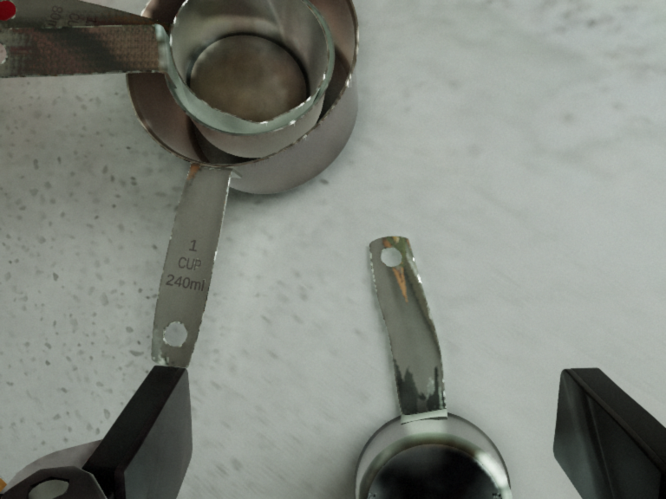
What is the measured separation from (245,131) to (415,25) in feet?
0.31

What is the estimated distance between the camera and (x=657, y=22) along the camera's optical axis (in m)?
0.23

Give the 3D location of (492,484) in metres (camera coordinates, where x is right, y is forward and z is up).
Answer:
(0.048, 0.169, -0.071)

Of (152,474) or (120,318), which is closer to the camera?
(152,474)

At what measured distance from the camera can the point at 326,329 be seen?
0.722 feet

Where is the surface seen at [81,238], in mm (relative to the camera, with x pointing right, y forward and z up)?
(-109, 243, 5)

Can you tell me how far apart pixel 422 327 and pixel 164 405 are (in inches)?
5.06

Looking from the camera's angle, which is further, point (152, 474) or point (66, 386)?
point (66, 386)

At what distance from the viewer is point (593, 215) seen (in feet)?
0.71

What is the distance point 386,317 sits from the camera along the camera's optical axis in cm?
21.6

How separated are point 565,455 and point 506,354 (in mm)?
95

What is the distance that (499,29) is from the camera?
9.32 inches

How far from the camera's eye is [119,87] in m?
0.26

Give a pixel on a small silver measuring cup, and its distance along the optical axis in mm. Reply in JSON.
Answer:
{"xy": [426, 428], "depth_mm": 183}

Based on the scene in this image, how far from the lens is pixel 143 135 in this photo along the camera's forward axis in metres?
0.25

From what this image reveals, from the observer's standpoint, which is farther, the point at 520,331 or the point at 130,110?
the point at 130,110

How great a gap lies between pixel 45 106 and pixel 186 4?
10.3 centimetres

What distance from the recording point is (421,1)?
24.4 centimetres
